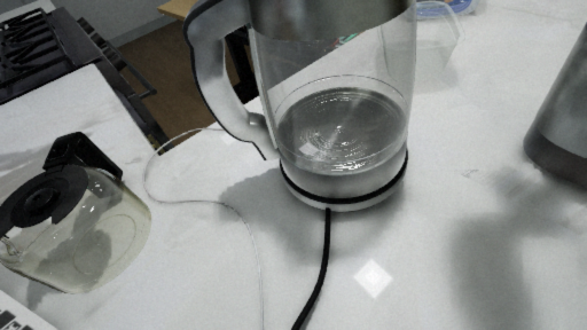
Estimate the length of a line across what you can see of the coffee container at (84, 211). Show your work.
Physical size ≈ 16.6 cm
Edge pixels: (28, 279), (120, 169)
Size in the image = √((120 − 28)² + (279 − 169)²) = 143 px
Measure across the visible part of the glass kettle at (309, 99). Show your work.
Physical size ≈ 19.1 cm
Edge pixels: (201, 99), (412, 99)
Size in the image = 412 − 201 = 211 px
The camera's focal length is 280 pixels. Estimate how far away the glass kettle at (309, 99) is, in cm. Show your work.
Distance = focal length × physical size ÷ size in the image = 280 × 19.1 ÷ 211 = 25.3 cm
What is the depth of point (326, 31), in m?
0.18
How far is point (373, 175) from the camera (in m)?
0.28
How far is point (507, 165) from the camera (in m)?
0.32
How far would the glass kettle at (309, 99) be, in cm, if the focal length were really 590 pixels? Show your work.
Distance = focal length × physical size ÷ size in the image = 590 × 19.1 ÷ 211 = 53.4 cm
